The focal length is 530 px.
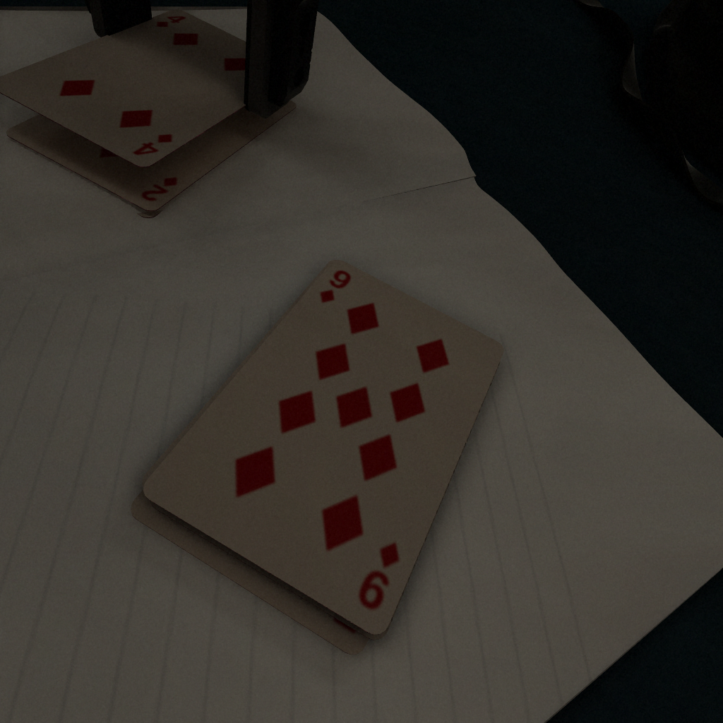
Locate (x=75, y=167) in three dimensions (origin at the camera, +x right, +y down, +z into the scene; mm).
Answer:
(-89, -60, 165)

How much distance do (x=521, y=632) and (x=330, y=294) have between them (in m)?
0.10

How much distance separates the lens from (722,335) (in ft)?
0.65

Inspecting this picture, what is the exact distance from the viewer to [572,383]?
0.16 m

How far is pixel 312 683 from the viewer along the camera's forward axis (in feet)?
0.34

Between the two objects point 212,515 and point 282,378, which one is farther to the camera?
point 282,378

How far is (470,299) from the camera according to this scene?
0.17m

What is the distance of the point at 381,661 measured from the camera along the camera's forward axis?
10.7 cm

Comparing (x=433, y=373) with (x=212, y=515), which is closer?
(x=212, y=515)

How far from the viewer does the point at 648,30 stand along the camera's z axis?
0.38m

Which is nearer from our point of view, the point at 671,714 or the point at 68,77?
the point at 671,714

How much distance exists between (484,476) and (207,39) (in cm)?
18.5

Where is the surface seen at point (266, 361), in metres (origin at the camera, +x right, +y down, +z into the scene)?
(-0.024, 0.000, 0.133)

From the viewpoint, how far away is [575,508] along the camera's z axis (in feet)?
0.45

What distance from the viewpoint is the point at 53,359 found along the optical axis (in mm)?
129

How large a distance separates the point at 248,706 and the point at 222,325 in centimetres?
9.0

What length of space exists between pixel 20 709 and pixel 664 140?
332mm
